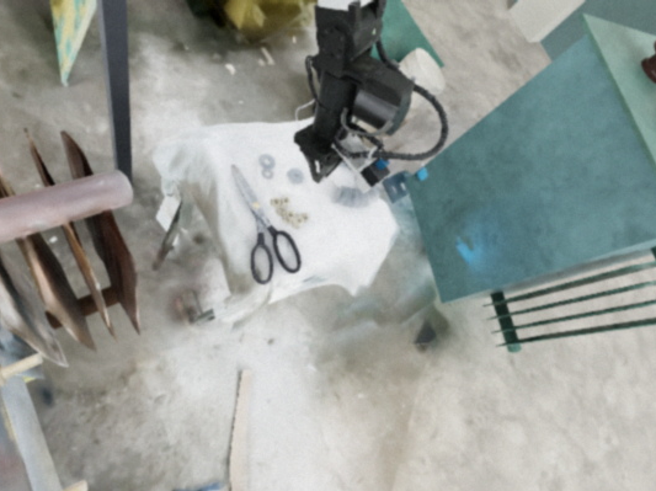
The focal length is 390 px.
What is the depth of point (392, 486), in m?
1.37
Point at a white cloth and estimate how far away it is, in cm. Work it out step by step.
Position in the image: (335, 259)
Endpoints: (219, 124), (316, 286)
Size in the image = sqrt((316 - 219)^2 + (286 - 124)^2) = 189 px
Real size: about 36.0 cm
Distance = focal length * real size / size in the image = 390 * 36.0 / 189 = 74.3 cm
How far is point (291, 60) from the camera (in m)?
1.90
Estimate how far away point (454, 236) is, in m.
1.53
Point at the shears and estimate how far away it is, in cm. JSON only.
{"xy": [248, 195], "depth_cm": 69.2}
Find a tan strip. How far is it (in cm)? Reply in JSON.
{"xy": [238, 460], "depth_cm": 119.7}
